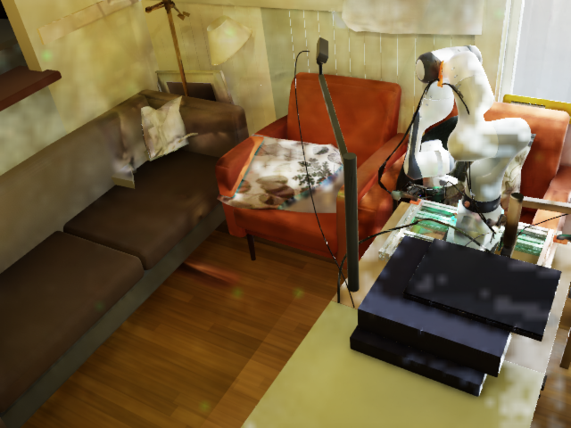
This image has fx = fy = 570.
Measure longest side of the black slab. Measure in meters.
0.36 m
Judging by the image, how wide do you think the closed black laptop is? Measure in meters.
0.36 m
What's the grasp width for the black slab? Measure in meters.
0.06 m
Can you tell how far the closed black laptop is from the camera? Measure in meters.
1.52 m
